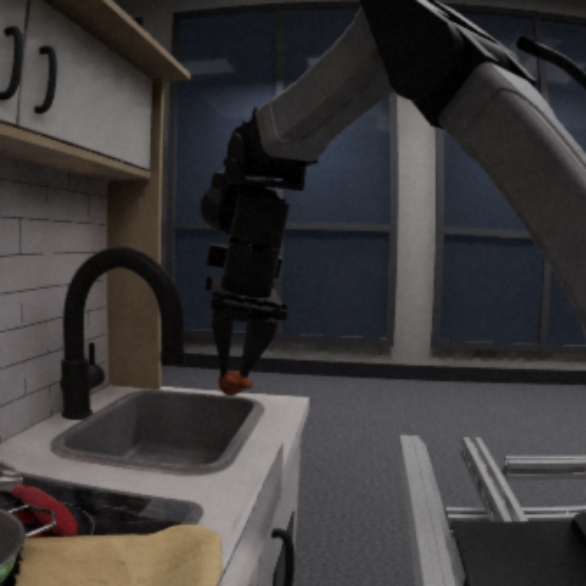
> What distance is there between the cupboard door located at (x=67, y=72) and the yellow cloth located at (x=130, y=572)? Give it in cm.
approximately 43.6 centimetres
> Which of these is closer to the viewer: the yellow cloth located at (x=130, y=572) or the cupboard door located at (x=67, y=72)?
the yellow cloth
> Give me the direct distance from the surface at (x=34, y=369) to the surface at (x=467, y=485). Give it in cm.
approximately 173.5 centimetres
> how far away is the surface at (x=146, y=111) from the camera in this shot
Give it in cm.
approximately 65.5 centimetres
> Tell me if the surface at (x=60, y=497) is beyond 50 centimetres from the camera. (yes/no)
no
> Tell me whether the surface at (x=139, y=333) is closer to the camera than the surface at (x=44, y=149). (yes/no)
no
